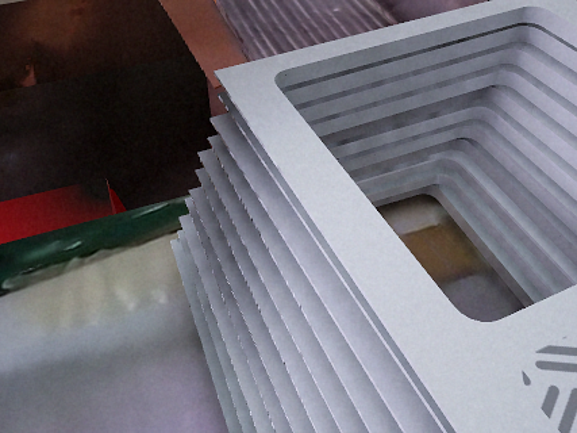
Prompt: From the camera's point of view, which is nearer: pixel (141, 112) or pixel (319, 106)?
Response: pixel (319, 106)

Prompt: Please tell me whether pixel (56, 129) or pixel (303, 191) is farther from the camera.
Response: pixel (56, 129)

Prompt: Estimate the camera's range to pixel (527, 140).
Response: 29.4 centimeters

Prompt: How distant is pixel (302, 387) from pixel (303, 191)?
Response: 7.4 centimeters

Prompt: Which is farther from the spot the photo was taken from, pixel (302, 387) or pixel (354, 37)?
Response: pixel (354, 37)

Prompt: What is the direct line distance between pixel (319, 106) and pixel (527, 140)?
Response: 12.3 centimeters

Prompt: How far is pixel (56, 129) to pixel (141, 112)?
Response: 27.3 centimeters

